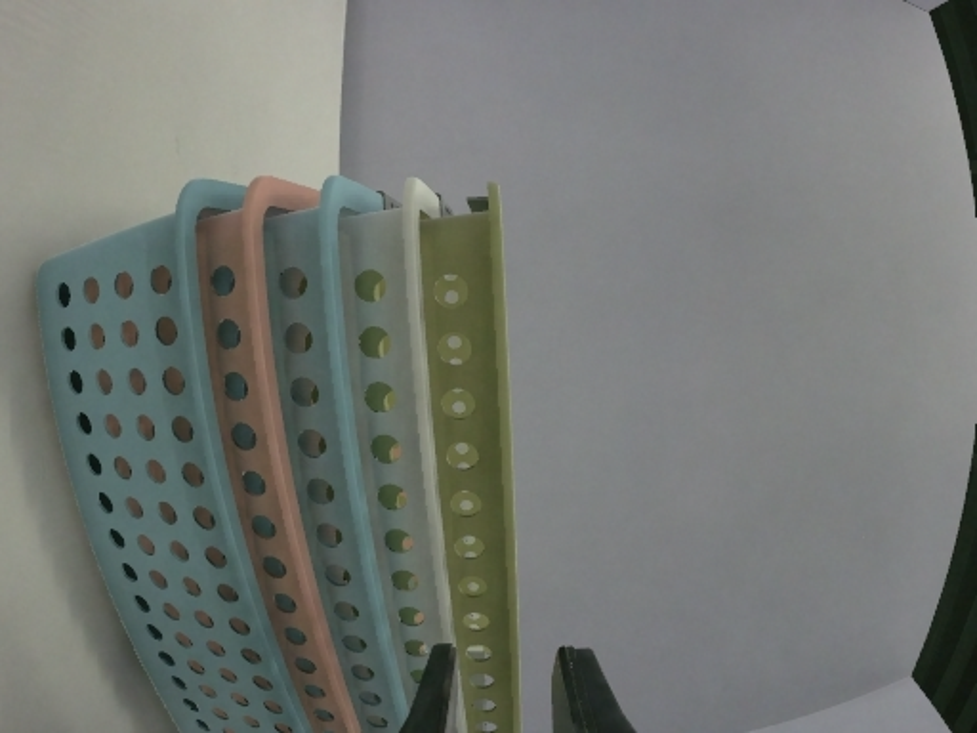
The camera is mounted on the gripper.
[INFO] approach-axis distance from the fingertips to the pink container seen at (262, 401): 26 mm
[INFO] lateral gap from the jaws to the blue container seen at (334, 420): Left by 46 mm
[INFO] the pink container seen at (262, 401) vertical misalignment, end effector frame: Up by 69 mm
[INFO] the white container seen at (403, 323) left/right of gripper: Left
